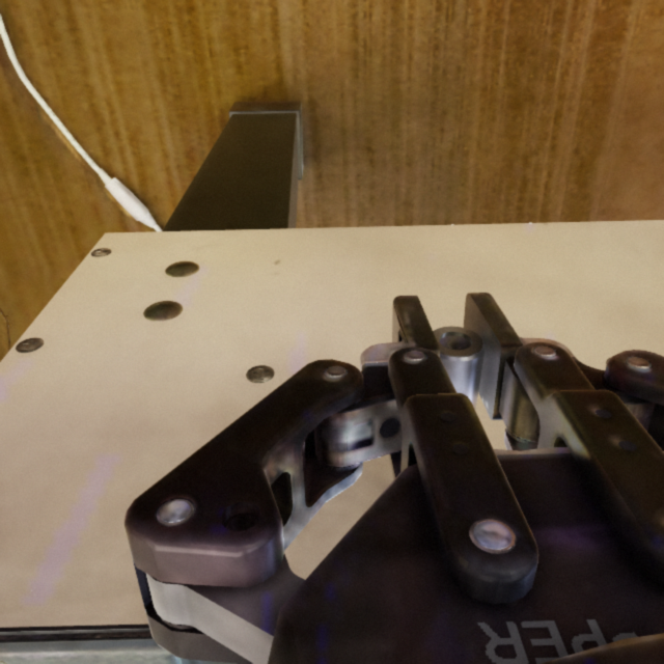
Measured from the camera, the spot at pixel (317, 636) is 69 millimetres away.
From the lens, the spot at pixel (386, 252) is about 371 millimetres away.
Seen from the camera, the spot at pixel (158, 328) lies at a depth of 298 millimetres.
Depth comparison of the spot at pixel (286, 258) and the spot at pixel (566, 61): the farther is the spot at pixel (566, 61).
The distance between the lens and the spot at pixel (535, 143) is 933 millimetres.
distance from the spot at pixel (317, 636) to the spot at pixel (535, 143) is roughly 991 millimetres
The range from the camera to the spot at pixel (71, 62) is 859 millimetres.
